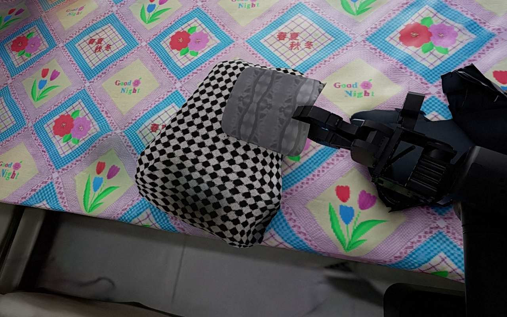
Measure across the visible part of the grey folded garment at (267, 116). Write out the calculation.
Real size: about 16.7 cm
Endpoints: (258, 145), (283, 72)
Apparent size = sqrt((283 - 258)^2 + (145 - 72)^2) = 77 px
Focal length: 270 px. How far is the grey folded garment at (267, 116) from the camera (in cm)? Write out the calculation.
Distance = focal length * real size / apparent size = 270 * 16.7 / 77 = 58.6 cm
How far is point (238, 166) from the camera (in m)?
0.591
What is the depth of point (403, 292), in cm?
87.0
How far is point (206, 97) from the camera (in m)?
0.634
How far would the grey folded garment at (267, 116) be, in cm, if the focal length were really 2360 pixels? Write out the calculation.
Distance = focal length * real size / apparent size = 2360 * 16.7 / 77 = 511.8 cm
